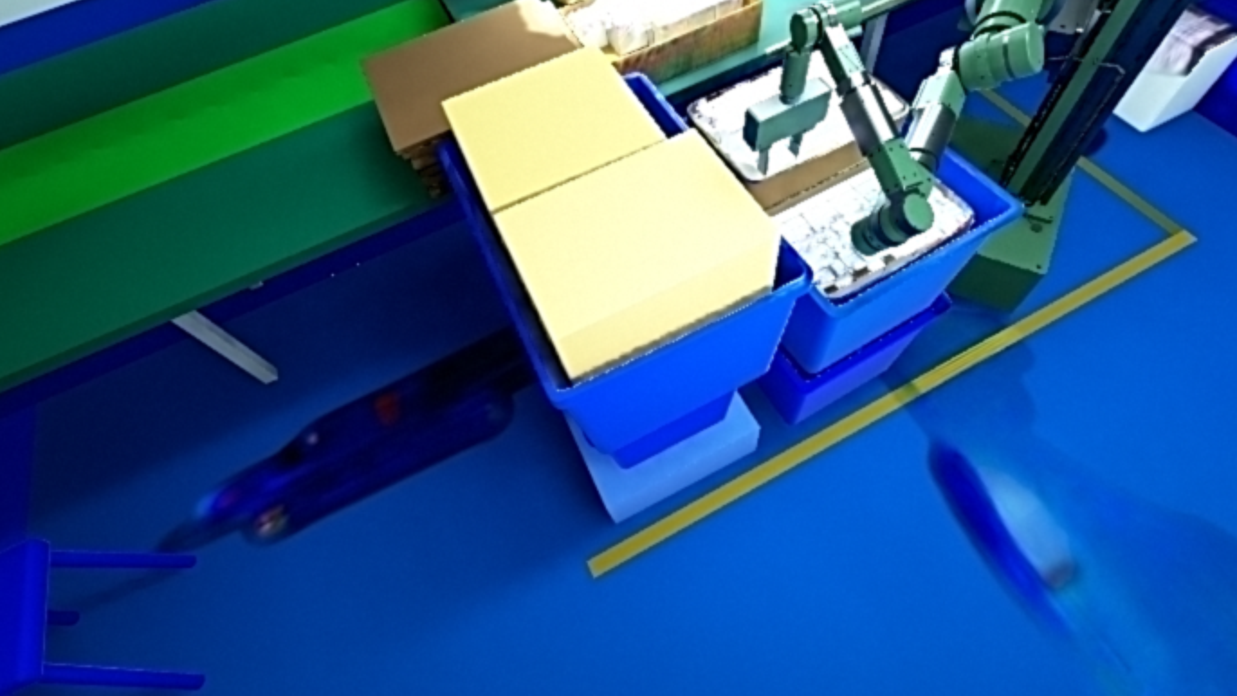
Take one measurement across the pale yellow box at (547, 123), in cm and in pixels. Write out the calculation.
Real size ≈ 29.1 cm
Edges: (465, 160), (629, 87)
Apparent size = sqrt((629 - 465)^2 + (160 - 87)^2) = 180 px
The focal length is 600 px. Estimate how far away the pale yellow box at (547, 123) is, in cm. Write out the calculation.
Depth = focal length * real size / apparent size = 600 * 29.1 / 180 = 97.0 cm
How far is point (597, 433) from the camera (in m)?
1.005
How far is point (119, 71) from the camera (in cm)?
157.8
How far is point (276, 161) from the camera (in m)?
1.320
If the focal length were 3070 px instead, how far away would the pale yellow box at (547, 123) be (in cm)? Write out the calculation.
Depth = focal length * real size / apparent size = 3070 * 29.1 / 180 = 496.3 cm
